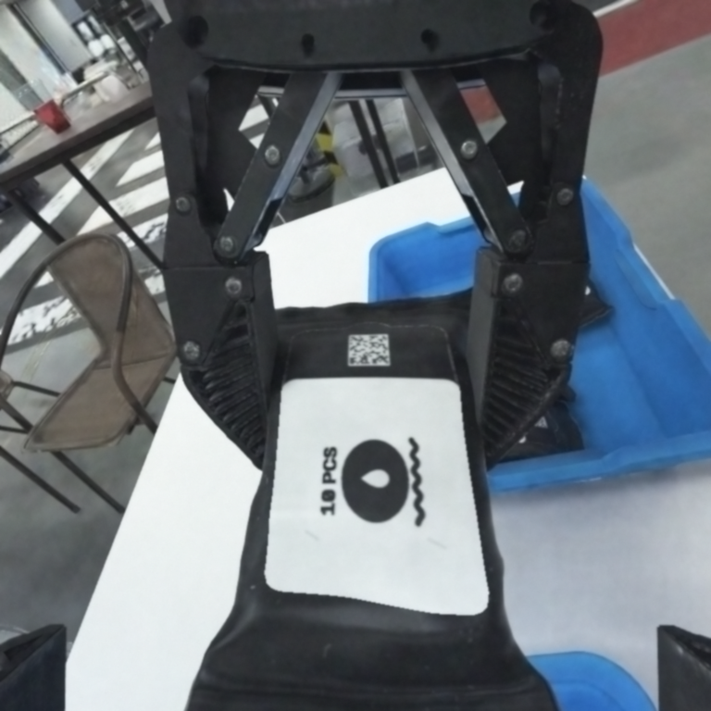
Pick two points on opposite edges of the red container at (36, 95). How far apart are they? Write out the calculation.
Physical size ≈ 8.3 cm
Edges: (24, 104), (47, 89)
Size in pixels = √((47 − 24)² + (104 − 89)²) = 27 px
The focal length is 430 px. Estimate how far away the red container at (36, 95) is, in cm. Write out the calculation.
Depth = focal length × physical size / size in pixels = 430 × 8.3 / 27 = 132.2 cm
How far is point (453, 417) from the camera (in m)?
0.127
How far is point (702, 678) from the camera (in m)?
0.066
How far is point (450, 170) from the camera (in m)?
0.123
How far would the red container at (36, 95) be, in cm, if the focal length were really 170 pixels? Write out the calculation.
Depth = focal length × physical size / size in pixels = 170 × 8.3 / 27 = 52.3 cm
